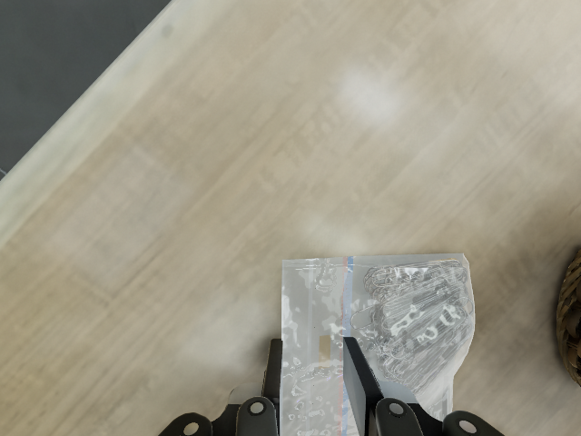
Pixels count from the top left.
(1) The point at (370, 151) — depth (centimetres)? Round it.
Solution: The camera is 12 cm from the point at (370, 151).
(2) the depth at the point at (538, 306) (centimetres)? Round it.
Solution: Approximately 14 cm.
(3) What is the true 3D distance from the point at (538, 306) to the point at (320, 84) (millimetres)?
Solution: Just about 175 mm.
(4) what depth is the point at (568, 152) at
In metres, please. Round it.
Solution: Looks like 0.13 m.
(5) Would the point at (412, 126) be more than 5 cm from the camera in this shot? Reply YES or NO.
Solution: YES
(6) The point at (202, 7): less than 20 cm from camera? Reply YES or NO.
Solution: YES
